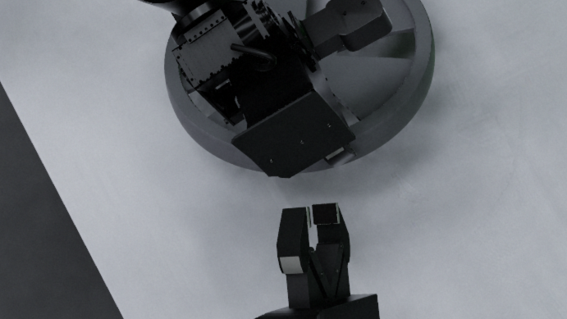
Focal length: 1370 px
**The spot at (365,188) or the spot at (41,226), farther from camera?**
The spot at (41,226) is more distant.

**The spot at (230,11) to the spot at (365,188), how far?**
Around 0.32 meters.

**What depth would a depth sensor at the camera report for the spot at (328,47)?**
The camera is 1.26 meters from the spot at (328,47).

**Of the spot at (60,278) and the spot at (141,73), which has the smaller depth?**
The spot at (141,73) is nearer.

**how far the spot at (328,47) from the spot at (60,278)**
It comes to 1.09 meters.

